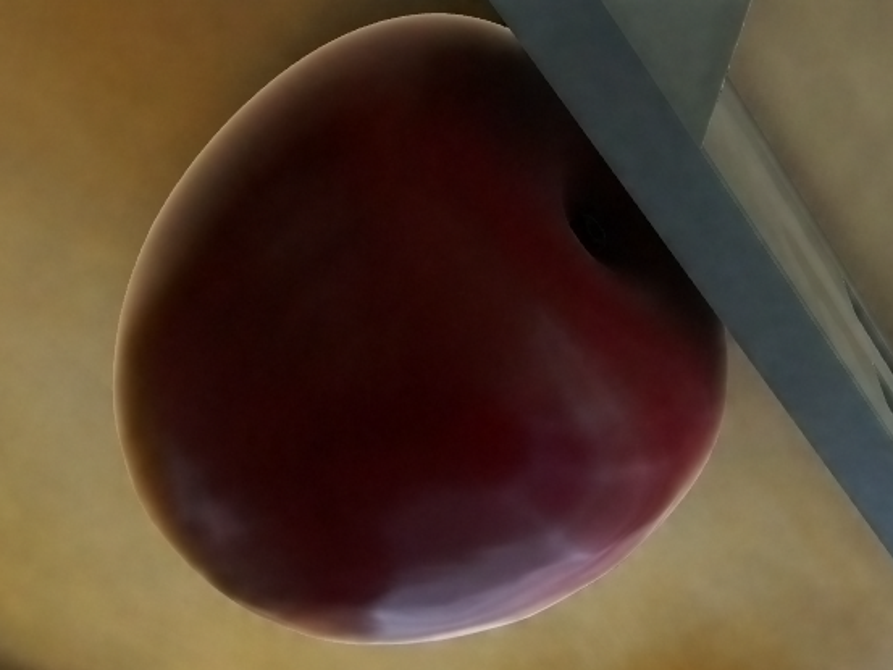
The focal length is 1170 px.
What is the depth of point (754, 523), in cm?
23.3
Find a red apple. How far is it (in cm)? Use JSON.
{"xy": [309, 386], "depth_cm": 12.1}
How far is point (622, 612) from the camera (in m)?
0.253
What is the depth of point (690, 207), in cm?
12.3
